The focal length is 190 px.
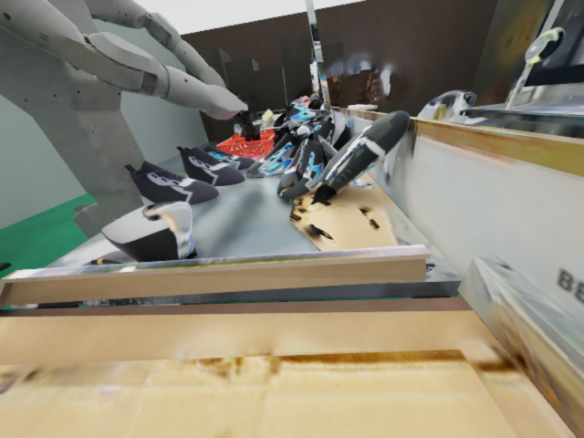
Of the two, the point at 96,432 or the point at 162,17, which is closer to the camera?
the point at 96,432

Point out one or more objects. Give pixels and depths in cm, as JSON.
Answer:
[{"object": "dark shoe", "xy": [297, 172], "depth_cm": 52.9}, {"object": "red plastic basket", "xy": [267, 145], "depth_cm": 99.9}]

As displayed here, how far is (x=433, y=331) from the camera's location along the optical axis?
0.622 ft

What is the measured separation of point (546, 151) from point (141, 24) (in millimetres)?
1546

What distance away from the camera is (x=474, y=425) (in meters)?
0.131

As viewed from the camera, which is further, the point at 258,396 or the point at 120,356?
the point at 120,356

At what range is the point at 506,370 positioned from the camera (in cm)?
15.9

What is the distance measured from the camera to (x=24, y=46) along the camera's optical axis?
0.518m

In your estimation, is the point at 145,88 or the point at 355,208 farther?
the point at 145,88

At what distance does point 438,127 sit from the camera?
304 mm

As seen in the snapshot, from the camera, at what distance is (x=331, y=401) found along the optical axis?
0.150 meters

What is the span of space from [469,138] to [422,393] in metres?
0.290

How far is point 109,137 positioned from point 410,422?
3.404ft

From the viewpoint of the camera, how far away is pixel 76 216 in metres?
0.867

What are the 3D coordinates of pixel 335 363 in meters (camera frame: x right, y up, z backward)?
(0.039, -0.130, -0.171)

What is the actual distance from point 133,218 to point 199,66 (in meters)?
1.248

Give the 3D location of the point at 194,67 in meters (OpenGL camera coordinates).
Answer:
(-0.554, 0.866, -1.088)

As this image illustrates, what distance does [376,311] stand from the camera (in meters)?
0.219
